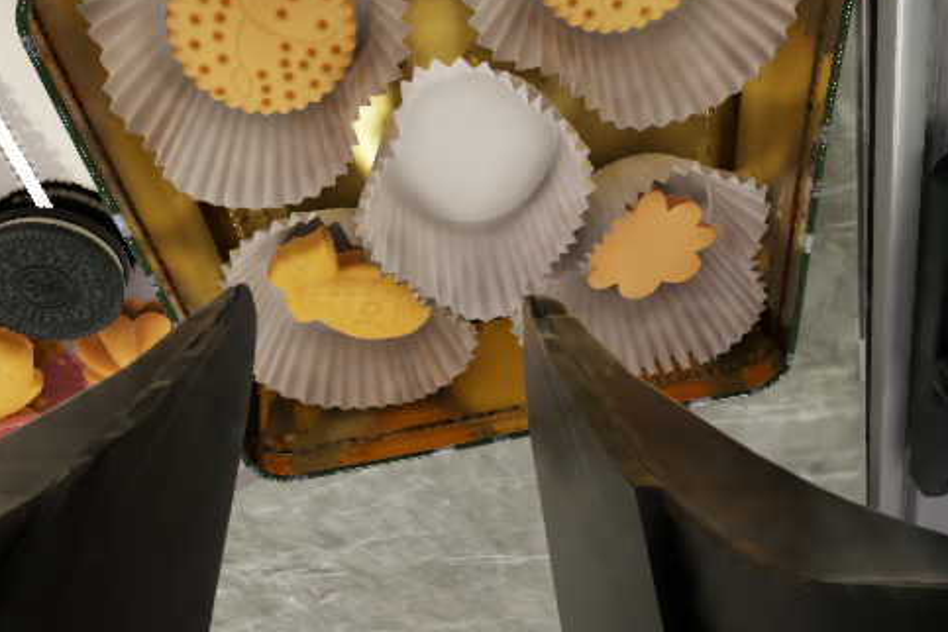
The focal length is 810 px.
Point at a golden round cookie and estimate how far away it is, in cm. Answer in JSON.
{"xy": [265, 6], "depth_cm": 20.1}
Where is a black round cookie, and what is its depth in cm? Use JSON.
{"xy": [40, 265], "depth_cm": 24.4}
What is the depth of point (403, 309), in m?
0.26
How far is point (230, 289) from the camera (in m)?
0.14
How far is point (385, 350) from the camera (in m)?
0.28
